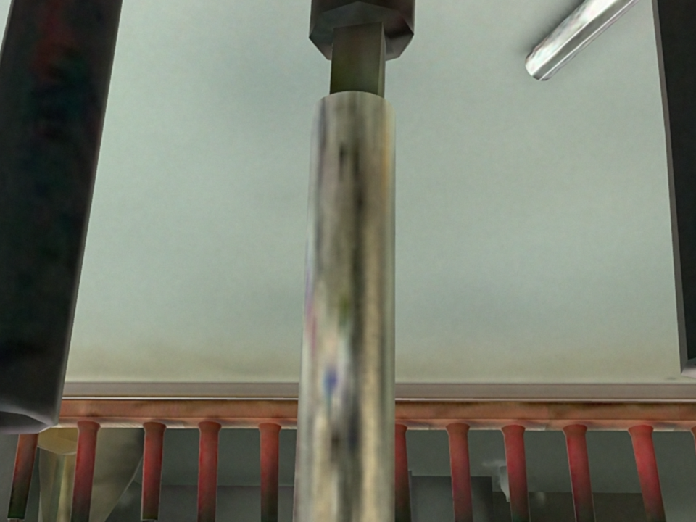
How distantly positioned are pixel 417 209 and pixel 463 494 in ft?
1.188

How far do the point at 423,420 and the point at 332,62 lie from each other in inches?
25.13

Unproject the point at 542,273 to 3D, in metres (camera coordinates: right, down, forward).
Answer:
(0.114, 0.007, 0.520)

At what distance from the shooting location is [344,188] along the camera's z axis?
4.65 inches

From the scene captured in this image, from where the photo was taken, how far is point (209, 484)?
0.738 metres

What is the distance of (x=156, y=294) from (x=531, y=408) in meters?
0.343

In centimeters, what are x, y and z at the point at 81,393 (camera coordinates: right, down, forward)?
(-22.9, 11.4, 75.6)

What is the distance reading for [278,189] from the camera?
1.401ft

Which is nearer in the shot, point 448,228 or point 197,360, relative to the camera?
point 448,228

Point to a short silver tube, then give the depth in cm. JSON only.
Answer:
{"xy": [544, 64], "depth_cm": 31.3}

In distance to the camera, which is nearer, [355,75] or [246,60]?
[355,75]

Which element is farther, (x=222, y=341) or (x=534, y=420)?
(x=534, y=420)

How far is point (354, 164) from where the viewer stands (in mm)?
120

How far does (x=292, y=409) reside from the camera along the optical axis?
2.458 ft

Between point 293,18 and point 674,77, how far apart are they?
7.90 inches

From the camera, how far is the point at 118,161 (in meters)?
0.403

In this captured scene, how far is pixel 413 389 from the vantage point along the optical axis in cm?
74.4

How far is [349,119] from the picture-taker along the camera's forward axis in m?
0.122
